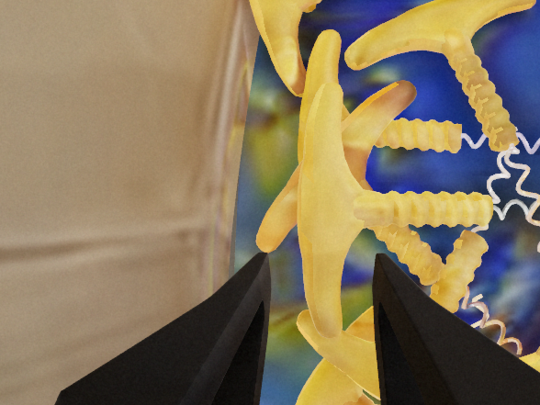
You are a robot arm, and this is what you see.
The straight-line distance between the gripper tips and the yellow corkscrew at column 406, row 132 is 0.057 m.
In the pointing direction, the distance still to close between the jaws and the yellow t-shaped corkscrew at column 342, row 209 is 0.009 m.
The point at column 264, row 19 is positioned to the gripper's left.
The Euclidean distance from the gripper fingertips to the point at column 423, row 28 is 0.093 m.
